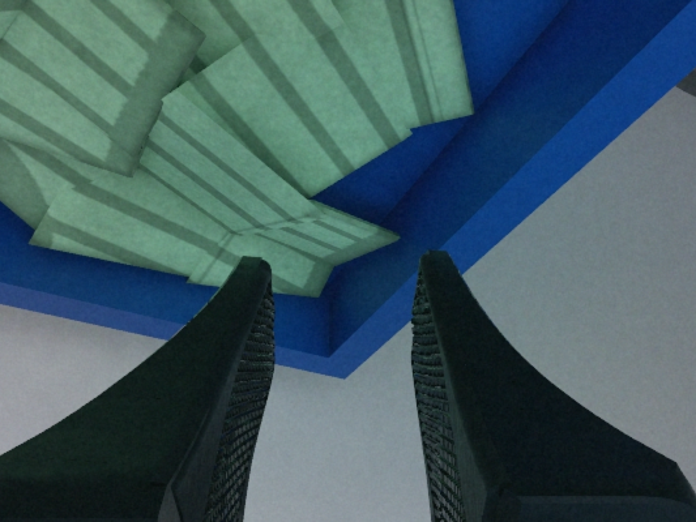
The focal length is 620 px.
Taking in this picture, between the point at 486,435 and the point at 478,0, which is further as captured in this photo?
the point at 478,0

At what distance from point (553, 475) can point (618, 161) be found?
0.848m

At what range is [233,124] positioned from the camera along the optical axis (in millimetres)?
266

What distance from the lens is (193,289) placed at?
1.164 ft

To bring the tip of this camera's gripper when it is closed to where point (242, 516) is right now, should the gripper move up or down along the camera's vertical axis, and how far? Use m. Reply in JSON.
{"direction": "down", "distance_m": 0.037}

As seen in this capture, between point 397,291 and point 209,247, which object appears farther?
point 209,247

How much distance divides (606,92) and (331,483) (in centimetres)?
28.1

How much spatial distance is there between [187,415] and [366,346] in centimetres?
28.5

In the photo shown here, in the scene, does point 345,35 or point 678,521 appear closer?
point 678,521

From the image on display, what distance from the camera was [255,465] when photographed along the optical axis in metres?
0.370

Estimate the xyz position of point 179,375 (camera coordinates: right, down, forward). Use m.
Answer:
(-0.024, 0.016, 0.088)

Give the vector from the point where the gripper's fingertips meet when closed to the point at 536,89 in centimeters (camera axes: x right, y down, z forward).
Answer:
(7.7, -7.7, 11.6)

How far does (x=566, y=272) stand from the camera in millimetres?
628

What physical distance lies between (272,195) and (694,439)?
0.500 metres

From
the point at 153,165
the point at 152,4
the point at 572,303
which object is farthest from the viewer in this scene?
the point at 572,303

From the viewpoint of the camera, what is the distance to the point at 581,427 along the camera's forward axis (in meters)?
0.076

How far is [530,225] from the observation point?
0.645m

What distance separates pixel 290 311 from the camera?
37.7cm

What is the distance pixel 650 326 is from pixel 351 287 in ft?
1.386

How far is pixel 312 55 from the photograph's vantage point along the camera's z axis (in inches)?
9.95

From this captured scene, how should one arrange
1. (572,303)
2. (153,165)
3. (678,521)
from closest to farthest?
(678,521) → (153,165) → (572,303)

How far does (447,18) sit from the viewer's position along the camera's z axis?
24.6 cm

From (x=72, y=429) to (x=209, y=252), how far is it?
10.95 inches

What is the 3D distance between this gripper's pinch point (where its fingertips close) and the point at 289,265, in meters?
0.239

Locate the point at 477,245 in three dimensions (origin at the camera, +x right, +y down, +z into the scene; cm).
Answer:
(6.0, -0.7, 28.4)

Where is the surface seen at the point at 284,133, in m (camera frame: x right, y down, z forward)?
(-0.029, -0.057, 0.276)

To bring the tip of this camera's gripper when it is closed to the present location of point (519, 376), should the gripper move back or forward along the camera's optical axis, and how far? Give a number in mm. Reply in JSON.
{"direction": "back", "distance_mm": 45}
